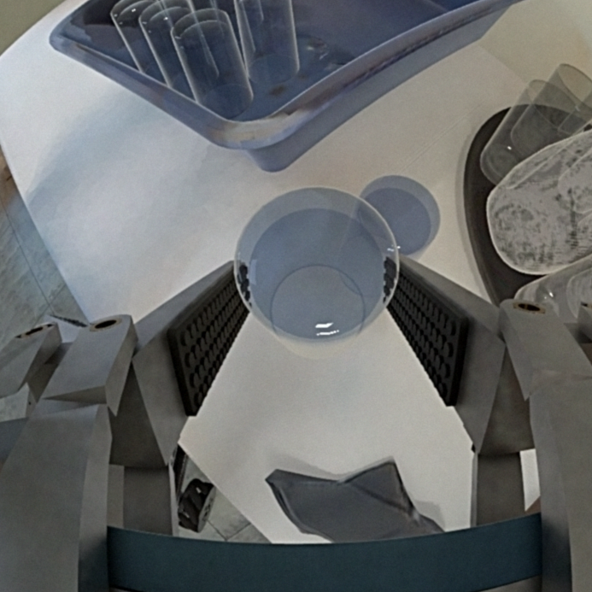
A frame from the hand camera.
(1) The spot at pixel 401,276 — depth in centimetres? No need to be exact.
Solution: 10 centimeters
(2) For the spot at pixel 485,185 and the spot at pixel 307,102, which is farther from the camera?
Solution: The spot at pixel 485,185
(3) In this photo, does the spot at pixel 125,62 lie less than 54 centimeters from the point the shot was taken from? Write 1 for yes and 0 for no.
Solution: 1
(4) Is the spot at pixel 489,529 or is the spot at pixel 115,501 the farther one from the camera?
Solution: The spot at pixel 115,501
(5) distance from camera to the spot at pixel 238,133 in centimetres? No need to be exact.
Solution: 19 centimeters
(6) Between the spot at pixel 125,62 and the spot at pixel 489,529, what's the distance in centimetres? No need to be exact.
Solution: 54 centimeters
